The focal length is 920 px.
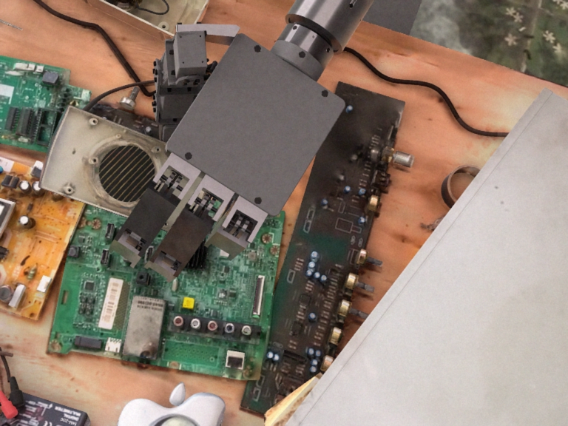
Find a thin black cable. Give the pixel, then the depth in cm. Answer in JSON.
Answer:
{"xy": [97, 98], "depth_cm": 85.7}

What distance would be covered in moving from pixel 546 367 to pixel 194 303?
1.095ft

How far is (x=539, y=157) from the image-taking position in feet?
2.259

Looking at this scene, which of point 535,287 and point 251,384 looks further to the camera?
point 251,384

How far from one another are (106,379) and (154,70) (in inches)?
11.24

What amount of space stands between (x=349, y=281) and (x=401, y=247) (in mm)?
69

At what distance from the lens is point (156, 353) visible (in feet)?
2.658

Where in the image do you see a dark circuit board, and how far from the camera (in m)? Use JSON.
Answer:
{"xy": [334, 258], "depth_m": 0.859}

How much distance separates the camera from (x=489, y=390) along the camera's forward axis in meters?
0.619

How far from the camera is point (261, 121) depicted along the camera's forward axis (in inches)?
26.13

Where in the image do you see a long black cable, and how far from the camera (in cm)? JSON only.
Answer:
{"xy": [402, 81], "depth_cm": 90.5}

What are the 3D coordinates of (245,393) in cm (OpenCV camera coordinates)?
(-3.5, 16.1, 82.0)

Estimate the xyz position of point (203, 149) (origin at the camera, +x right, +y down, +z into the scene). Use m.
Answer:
(-0.058, -0.046, 0.655)

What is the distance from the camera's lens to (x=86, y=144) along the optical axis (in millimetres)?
749

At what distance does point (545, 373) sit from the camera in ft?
2.029

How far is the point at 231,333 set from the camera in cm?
81.8

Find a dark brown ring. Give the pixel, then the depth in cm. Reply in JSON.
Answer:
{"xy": [449, 200], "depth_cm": 87.8}

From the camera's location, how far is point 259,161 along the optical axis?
66.1 cm

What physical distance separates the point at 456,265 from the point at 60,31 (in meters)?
0.461

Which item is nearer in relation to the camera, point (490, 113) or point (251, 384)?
point (251, 384)

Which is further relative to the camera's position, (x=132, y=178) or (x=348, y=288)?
(x=348, y=288)
